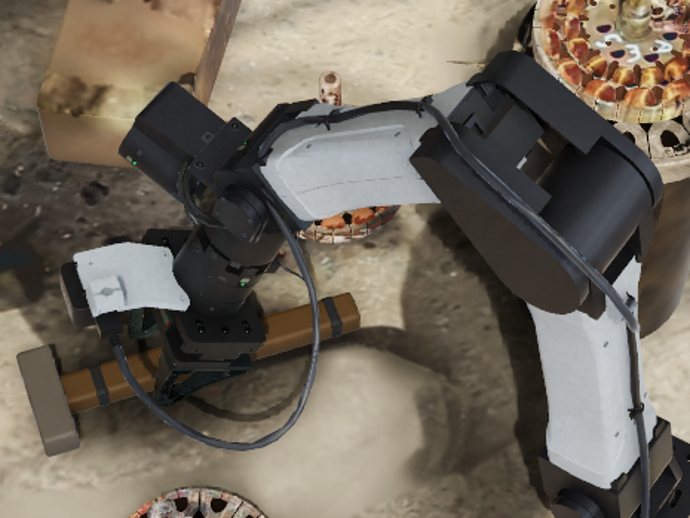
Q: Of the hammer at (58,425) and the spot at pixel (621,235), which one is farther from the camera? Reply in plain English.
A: The hammer at (58,425) is further away.
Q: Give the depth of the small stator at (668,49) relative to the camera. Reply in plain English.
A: The camera is 4.5ft from the small stator at (668,49).
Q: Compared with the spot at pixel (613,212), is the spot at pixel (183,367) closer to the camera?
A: Nope
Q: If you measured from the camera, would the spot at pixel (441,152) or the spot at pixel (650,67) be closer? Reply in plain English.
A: The spot at pixel (441,152), I think.
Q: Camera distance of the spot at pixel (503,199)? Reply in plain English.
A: I'd say 3.8ft.
